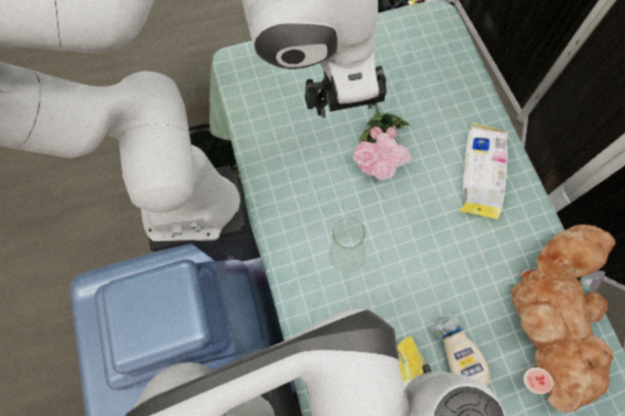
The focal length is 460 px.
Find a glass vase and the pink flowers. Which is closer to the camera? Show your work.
Glass vase: at (345, 251), depth ≈ 91.1 cm
Pink flowers: at (378, 155), depth ≈ 109.1 cm
Comparison: 91.1 < 109.1
Closer to the camera: glass vase
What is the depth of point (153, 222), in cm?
101.8
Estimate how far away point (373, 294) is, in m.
1.071
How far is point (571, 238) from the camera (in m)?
1.019
